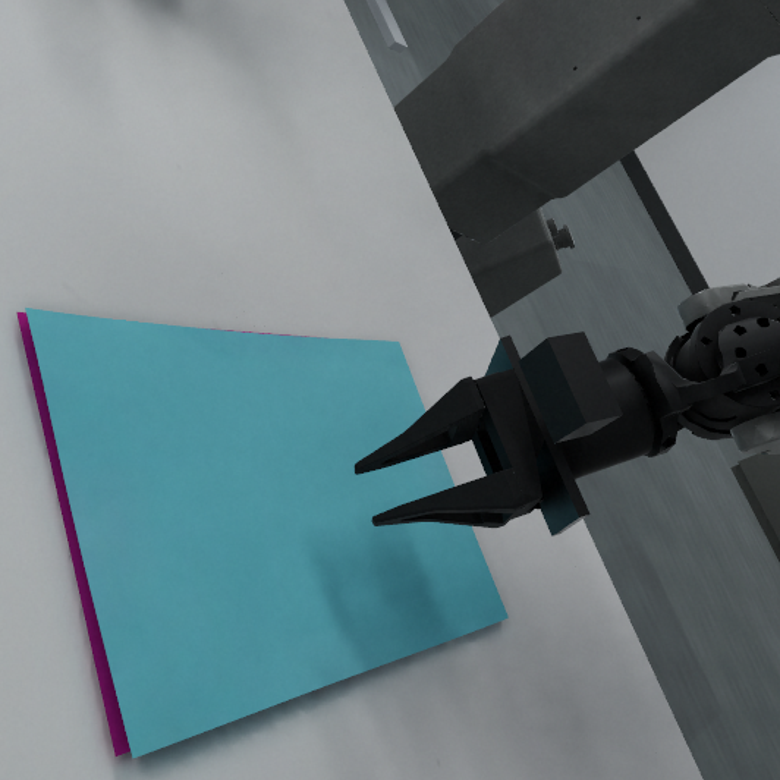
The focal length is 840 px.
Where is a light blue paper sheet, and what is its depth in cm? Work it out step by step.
Position in the image: (229, 465)
Opposite edges: (186, 327), (320, 687)
Size in the image = √((320 - 186)² + (687 - 327)²) = 384 px
Actual size ≈ 21.3 cm
Distance from the camera = focal length · actual size / size in the image = 840 · 21.3 / 384 = 46.6 cm
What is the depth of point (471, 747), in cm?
50.1
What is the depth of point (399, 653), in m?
0.49
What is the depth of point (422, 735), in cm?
47.9
